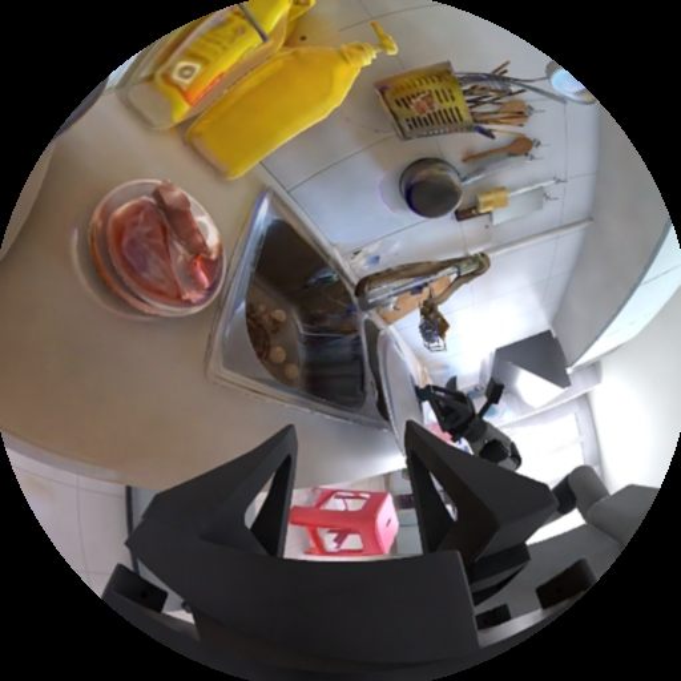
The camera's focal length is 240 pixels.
the utensil holder at <443, 108> distance from lens: 241 mm
point-to-point distance the cleaver at <526, 202>–the utensil holder at <443, 108>: 424 mm
range the stainless double sink at <334, 354> to the wooden spoon at <524, 148>: 737 mm
more distant of the silver pot lid at <402, 378> / the yellow plastic bottle at <287, 105>: the silver pot lid
the stainless double sink at <334, 354> z-depth: 627 mm
distance between the silver pot lid at <402, 378> and the red plastic stool at <382, 520>: 972 mm
front-most of the cleaver at <526, 202>, the surface at <490, 487>: the surface at <490, 487>
the red plastic stool at <382, 520> distance from viewpoint: 941 mm
